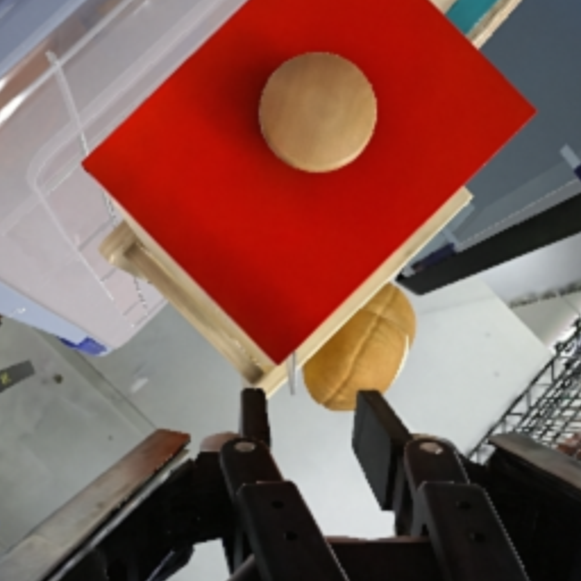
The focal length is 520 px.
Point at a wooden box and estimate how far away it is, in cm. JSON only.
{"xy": [223, 228], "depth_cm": 16.1}
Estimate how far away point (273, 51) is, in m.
0.161
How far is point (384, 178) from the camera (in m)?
0.161
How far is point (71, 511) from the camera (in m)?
0.092
